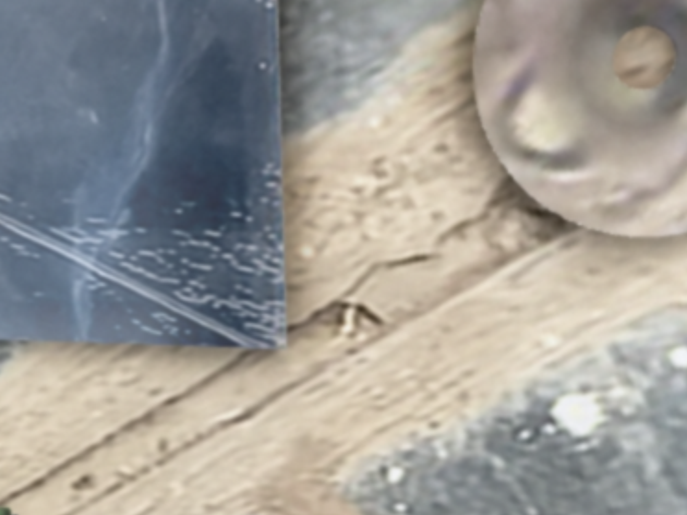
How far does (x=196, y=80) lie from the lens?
292 millimetres

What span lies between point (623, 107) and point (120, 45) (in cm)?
14.6

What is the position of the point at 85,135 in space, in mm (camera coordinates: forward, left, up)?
(300, 76, 36)

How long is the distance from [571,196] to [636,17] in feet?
0.177

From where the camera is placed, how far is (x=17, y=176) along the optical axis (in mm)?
306

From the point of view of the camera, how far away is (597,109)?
30.0 centimetres

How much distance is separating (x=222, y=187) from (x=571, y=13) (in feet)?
0.363

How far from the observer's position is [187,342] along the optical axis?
312mm

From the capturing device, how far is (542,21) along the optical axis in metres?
0.284

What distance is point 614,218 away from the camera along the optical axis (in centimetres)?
29.6

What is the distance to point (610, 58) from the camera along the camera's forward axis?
297mm

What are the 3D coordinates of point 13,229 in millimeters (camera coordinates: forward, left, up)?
(310, 101, 8)

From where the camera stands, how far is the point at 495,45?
28.5 centimetres

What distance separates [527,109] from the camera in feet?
0.952

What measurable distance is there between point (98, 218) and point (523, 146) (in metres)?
0.127

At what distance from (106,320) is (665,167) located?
0.564ft

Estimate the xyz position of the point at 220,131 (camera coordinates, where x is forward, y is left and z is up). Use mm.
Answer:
(294, 35, 36)

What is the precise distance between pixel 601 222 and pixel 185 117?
0.404ft
